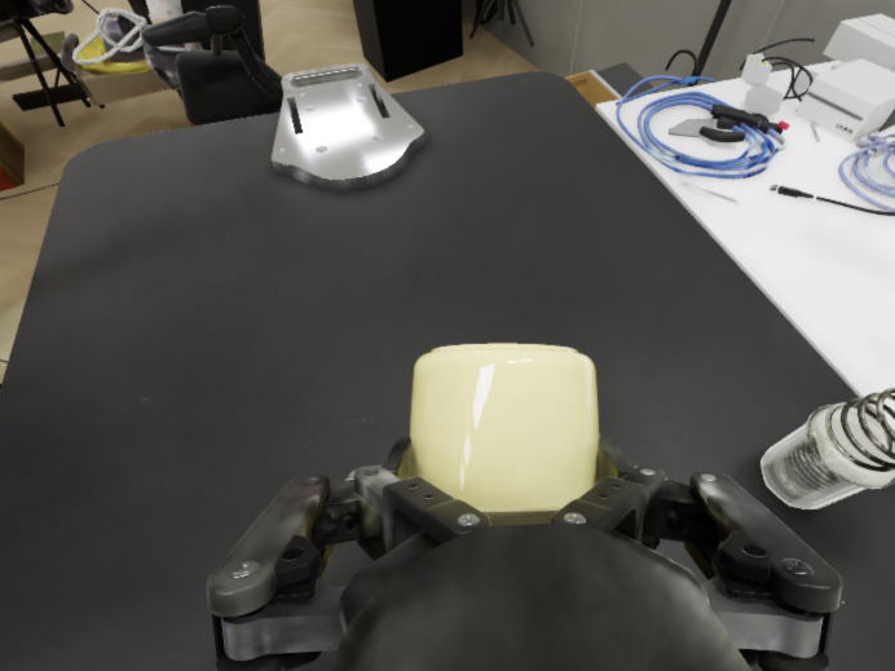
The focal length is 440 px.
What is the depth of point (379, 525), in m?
0.149
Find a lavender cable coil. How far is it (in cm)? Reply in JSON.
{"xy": [874, 144], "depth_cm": 57.4}
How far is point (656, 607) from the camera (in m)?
0.061
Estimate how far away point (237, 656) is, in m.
0.096
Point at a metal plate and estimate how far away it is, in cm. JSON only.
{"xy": [345, 107], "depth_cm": 58.6}
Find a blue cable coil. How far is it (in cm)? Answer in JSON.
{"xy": [753, 133], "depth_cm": 61.4}
